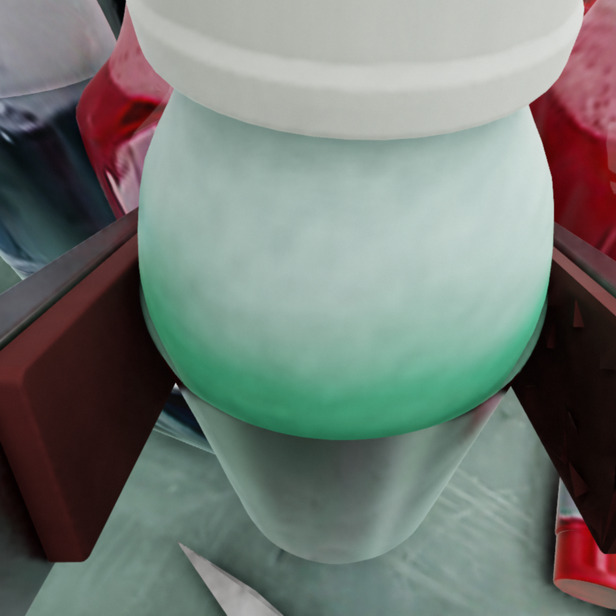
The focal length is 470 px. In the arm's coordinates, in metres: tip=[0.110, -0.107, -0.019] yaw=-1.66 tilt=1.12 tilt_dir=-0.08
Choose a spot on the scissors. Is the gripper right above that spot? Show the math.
Scissors: pixel (238, 603)
Where the gripper would land: (337, 409)
Gap right in the picture ≈ -0.028 m
Gap up in the picture ≈ -0.037 m
Picture right, in the arm's axes = (cos(yaw), sin(yaw)) = (cos(-1.66), sin(-1.66)) = (-0.089, -0.996)
Picture up, in the arm's axes = (-sin(yaw), cos(yaw)) = (0.996, -0.089)
Move = gap right · picture right + gap up · picture up = -0.028 · (-0.089, -0.996) + (-0.037) · (0.996, -0.089) = (-0.034, 0.031) m
Target = tip + move = (0.110, -0.107) + (-0.034, 0.031) = (0.076, -0.076) m
Length of the move = √((-0.034)² + 0.031²) = 0.046 m
Lined up (within 0.02 m)? 0.046 ≥ 0.02, so no
